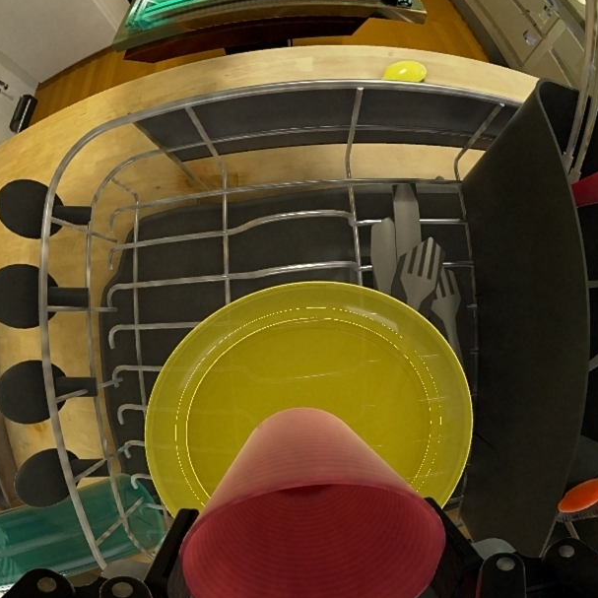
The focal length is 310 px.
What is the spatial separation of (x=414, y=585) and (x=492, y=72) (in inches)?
17.83

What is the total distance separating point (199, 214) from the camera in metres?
0.238

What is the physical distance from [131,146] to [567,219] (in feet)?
1.159

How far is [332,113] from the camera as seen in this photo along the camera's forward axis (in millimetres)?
157

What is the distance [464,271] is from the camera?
0.228 meters

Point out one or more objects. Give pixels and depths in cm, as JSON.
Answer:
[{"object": "dish rack", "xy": [254, 252], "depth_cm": 23.5}, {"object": "pink cup", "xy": [319, 487], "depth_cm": 14.1}, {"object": "grey utensil", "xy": [378, 255], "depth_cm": 19.4}]

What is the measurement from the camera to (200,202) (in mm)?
251

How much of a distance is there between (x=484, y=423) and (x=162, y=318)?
25.9 cm

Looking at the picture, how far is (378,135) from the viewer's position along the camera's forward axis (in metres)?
0.182

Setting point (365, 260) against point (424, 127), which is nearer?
point (424, 127)

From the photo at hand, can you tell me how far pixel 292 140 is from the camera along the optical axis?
18.7 centimetres

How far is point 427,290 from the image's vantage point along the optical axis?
0.187 m

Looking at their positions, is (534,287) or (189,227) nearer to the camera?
(534,287)

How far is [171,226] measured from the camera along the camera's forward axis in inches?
9.38

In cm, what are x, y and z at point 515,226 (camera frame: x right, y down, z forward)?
(11.8, -3.9, 13.4)

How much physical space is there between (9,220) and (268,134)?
17.3 centimetres

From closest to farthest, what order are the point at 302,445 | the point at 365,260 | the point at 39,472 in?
the point at 302,445, the point at 39,472, the point at 365,260

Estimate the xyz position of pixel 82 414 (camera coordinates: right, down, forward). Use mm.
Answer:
(-225, 121, 248)
